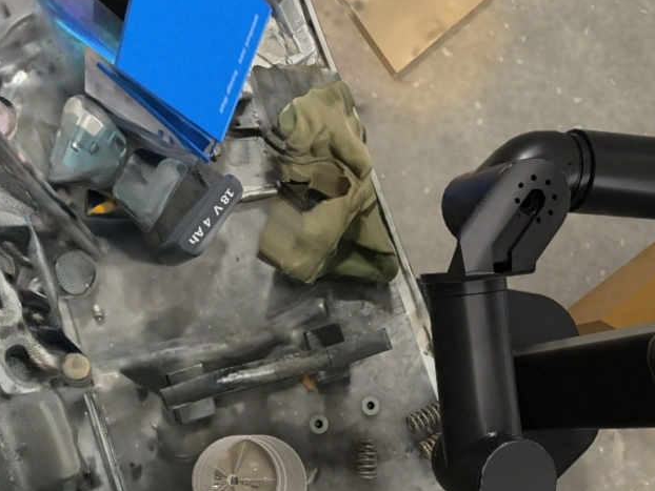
Next, the distance between the olive green rag near 317,145 and the cordless impact wrench near 98,157.
0.28 m
Depth of the blue box near 191,4 from the viewer?
1.29 m
What's the range from the camera to the olive green rag near 317,145?
1.35 m
How far does the surface at 444,342 lie from the point of view of this shot?
0.99 m
Does the translucent plastic container near 242,462 appear closer to the camera than the surface at 619,332 in this picture? Write 1 for yes and 0 for no.
1
please estimate depth for the cordless impact wrench near 98,157
1.28 m
